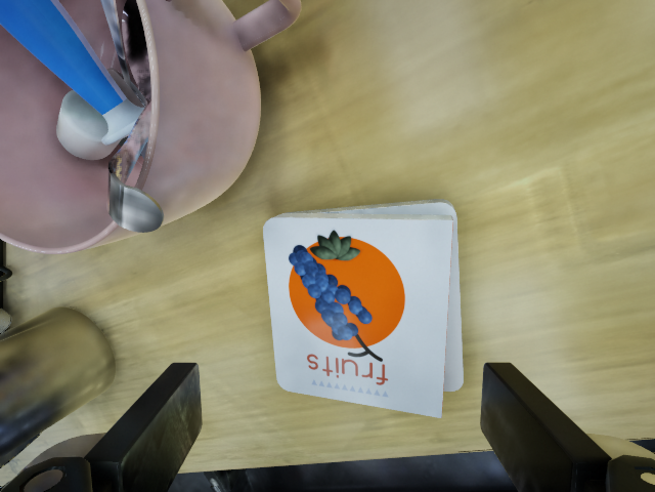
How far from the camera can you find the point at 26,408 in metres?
0.213

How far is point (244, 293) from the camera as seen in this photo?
0.709 ft

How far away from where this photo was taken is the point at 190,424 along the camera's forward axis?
0.090 metres

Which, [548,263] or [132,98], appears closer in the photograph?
[548,263]

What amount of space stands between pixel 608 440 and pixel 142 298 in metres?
0.258

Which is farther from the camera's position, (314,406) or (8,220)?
(314,406)

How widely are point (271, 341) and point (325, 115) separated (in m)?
0.142

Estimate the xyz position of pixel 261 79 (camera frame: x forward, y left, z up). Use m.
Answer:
(0.177, 0.034, 0.087)

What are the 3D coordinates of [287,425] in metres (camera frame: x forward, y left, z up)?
(0.235, 0.028, -0.125)

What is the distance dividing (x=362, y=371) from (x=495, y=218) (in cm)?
10.0

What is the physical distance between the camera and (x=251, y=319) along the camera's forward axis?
0.721 feet

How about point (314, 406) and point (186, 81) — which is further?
point (314, 406)

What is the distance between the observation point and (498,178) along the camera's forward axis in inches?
6.18

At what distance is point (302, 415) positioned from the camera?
229 mm

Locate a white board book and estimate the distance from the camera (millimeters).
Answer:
(332,287), 167 millimeters

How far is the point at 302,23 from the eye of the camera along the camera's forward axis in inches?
6.45

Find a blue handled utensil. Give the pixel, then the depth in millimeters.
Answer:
(85, 77), 139 millimeters

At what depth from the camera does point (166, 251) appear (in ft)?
0.740

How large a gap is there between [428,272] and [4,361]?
262 mm
